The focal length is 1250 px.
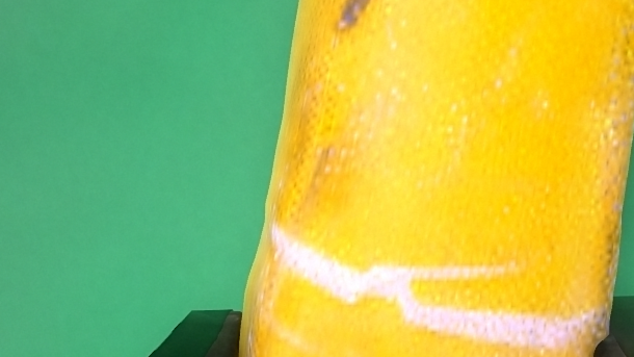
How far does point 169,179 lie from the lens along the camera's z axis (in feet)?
0.585

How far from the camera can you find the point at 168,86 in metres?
0.178

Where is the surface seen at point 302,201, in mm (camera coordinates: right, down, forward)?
(-1, 2, 102)

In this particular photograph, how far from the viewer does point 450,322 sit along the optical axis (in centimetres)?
9.9

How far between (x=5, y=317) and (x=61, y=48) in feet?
0.129

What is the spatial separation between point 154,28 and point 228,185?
0.080ft

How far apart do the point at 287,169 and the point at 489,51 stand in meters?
0.019

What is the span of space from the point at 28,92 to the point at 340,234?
0.306 ft

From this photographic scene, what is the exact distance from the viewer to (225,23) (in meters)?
0.176

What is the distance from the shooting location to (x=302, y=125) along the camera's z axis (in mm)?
103

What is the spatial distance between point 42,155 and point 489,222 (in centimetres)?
9.7

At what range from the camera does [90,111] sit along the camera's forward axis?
180mm

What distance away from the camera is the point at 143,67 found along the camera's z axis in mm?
178

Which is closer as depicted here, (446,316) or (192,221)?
(446,316)

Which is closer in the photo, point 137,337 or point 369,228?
point 369,228

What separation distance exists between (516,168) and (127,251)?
91mm

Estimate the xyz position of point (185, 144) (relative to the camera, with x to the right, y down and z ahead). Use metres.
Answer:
(-0.019, -0.005, 0.178)

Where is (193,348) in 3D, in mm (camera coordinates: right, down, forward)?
(-11, 14, 108)

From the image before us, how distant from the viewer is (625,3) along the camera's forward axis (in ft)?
0.338

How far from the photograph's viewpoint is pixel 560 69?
0.333ft
